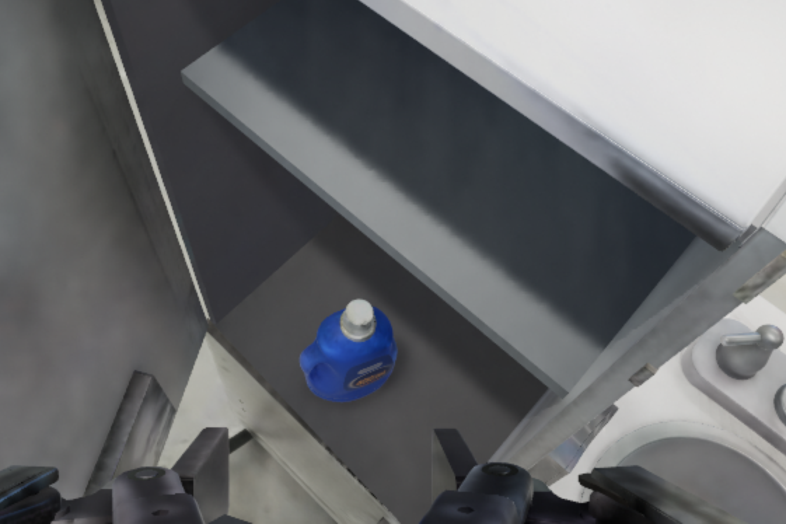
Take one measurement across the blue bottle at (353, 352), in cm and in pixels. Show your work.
Physical span ≈ 7.1 cm
Endpoints: (304, 372), (393, 337)
Span in the image = √((393 − 304)² + (372 − 337)²) = 96 px
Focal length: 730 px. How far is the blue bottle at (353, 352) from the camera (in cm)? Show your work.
Depth = focal length × physical span ÷ span in the image = 730 × 7.1 ÷ 96 = 54.0 cm
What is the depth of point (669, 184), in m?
0.147
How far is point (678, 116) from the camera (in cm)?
15.4
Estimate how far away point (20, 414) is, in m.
0.323
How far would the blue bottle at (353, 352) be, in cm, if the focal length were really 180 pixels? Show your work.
Depth = focal length × physical span ÷ span in the image = 180 × 7.1 ÷ 96 = 13.3 cm
